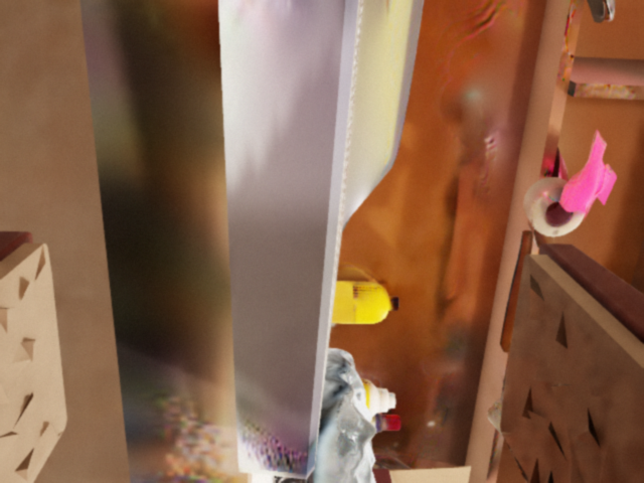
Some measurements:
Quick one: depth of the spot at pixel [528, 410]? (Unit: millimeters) roughly 64 millimeters
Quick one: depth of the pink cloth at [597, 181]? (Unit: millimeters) roughly 805 millimeters
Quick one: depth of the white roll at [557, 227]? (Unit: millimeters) roughly 818 millimeters
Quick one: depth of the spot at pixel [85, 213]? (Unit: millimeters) roughly 1006 millimeters
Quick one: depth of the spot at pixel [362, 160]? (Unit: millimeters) roughly 208 millimeters
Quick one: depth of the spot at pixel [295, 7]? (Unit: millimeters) roughly 74 millimeters
